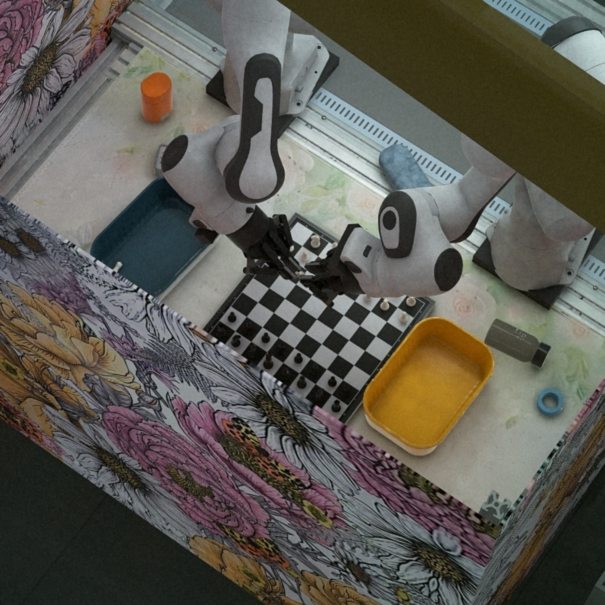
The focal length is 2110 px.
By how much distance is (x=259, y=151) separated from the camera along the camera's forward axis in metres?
3.427

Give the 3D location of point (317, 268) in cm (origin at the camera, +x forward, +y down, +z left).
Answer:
(368.8, -5.9, -2.6)

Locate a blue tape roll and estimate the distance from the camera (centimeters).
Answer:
[546, 412], 378.3 centimeters

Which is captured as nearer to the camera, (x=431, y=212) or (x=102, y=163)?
(x=431, y=212)

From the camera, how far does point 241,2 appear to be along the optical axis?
3.354m

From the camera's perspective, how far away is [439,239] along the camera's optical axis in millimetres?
3447

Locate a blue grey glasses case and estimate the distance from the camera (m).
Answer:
[403,176], 3.946 m

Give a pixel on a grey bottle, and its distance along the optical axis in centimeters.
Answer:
(523, 348), 379.7 centimeters

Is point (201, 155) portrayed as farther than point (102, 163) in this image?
No

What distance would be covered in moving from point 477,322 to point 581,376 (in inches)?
8.37

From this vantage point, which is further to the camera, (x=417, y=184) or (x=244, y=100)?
(x=417, y=184)

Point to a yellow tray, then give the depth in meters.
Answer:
[424,402], 3.794 meters

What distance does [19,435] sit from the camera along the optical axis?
4549 mm

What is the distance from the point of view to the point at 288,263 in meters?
3.709

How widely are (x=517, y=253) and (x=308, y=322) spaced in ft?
1.305

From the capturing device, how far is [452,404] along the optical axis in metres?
3.795

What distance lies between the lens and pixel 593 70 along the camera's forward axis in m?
3.246

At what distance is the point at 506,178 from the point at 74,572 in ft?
4.954

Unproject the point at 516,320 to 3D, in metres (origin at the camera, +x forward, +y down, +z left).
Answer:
(3.873, 0.033, -0.393)

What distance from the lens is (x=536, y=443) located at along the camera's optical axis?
377.3 cm

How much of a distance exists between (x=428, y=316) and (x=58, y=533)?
105.7 cm
